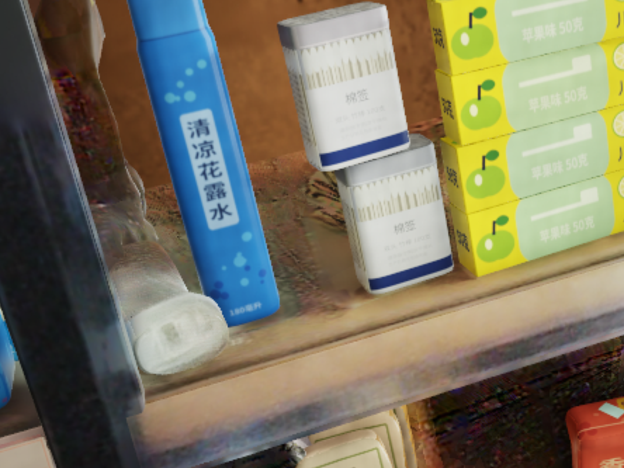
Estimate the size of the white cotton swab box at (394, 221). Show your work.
True size: about 6.9 cm
Edges: (387, 178), (406, 286)
Size in the image = sqrt((406 - 387)^2 + (286 - 178)^2) = 110 px
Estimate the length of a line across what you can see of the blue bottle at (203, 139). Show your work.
True size: about 4.2 cm
Edges: (163, 150), (238, 131)
Size in the image = sqrt((238 - 163)^2 + (150 - 131)^2) = 77 px
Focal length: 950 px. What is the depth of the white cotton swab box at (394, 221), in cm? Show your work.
Distance = focal length * true size / size in the image = 950 * 6.9 / 110 = 59.6 cm
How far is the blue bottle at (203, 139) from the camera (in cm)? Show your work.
Distance = focal length * true size / size in the image = 950 * 4.2 / 77 = 51.8 cm
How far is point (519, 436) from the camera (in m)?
0.773
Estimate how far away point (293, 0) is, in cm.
86.1
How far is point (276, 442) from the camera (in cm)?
52.7
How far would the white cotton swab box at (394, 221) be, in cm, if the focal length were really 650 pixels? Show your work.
Distance = focal length * true size / size in the image = 650 * 6.9 / 110 = 40.8 cm
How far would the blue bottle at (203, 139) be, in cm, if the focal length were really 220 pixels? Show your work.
Distance = focal length * true size / size in the image = 220 * 4.2 / 77 = 12.0 cm
